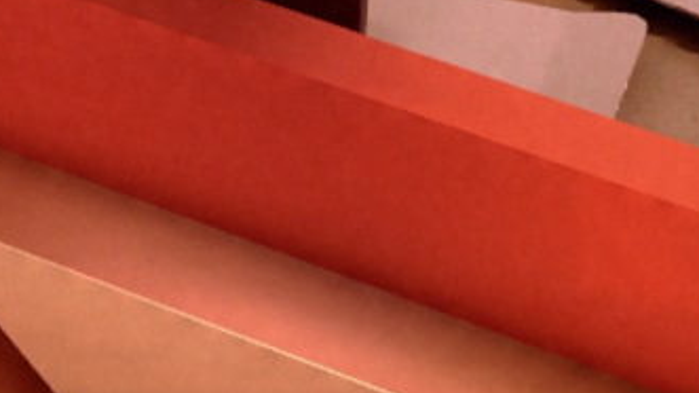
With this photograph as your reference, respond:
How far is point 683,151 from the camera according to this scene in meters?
0.382

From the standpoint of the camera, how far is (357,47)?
1.307 ft

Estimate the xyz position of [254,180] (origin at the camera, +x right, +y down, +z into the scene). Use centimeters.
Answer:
(-1.3, -0.2, 40.7)

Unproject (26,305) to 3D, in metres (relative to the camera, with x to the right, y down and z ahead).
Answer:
(-0.044, 0.015, 0.414)

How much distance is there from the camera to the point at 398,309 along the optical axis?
0.402m

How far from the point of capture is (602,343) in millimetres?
391

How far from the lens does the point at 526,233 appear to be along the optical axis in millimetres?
387

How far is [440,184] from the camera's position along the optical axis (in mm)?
391

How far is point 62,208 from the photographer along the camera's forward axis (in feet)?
1.370

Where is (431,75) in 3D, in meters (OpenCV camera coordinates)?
(0.011, -0.016, 0.394)

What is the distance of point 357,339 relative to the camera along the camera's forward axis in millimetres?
397

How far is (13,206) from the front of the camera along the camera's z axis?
0.418 m
